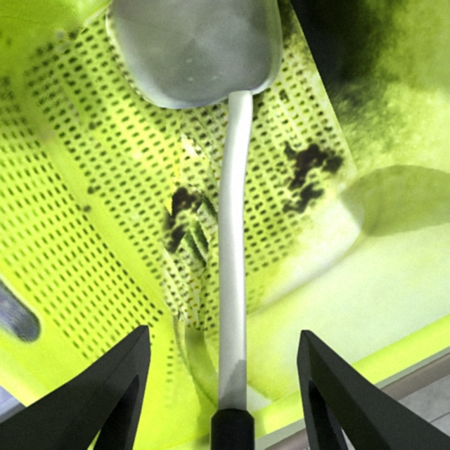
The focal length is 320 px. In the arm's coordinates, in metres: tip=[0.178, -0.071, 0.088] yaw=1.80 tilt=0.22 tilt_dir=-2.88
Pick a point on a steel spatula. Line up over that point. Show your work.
Steel spatula: pixel (155, 37)
Where the gripper would land: (225, 279)
Offset right in the image ≈ -0.048 m
Offset up in the image ≈ 0.131 m
Image right, in the arm's axes = (cos(yaw), sin(yaw)) = (cos(1.80), sin(1.80)) = (-0.227, 0.974)
Image up, in the arm's axes = (-sin(yaw), cos(yaw)) = (-0.974, -0.227)
Move = offset right × image right + offset up × image up = -0.048 × (-0.227, 0.974) + 0.131 × (-0.974, -0.227) = (-0.117, -0.076) m
Goal = tip + move = (0.178, -0.071) + (-0.117, -0.076) = (0.061, -0.147) m
Length of the move = √((-0.117)² + (-0.076)²) = 0.140 m
Lined up before the move (within 0.02 m)? 0.140 ≥ 0.02, so no
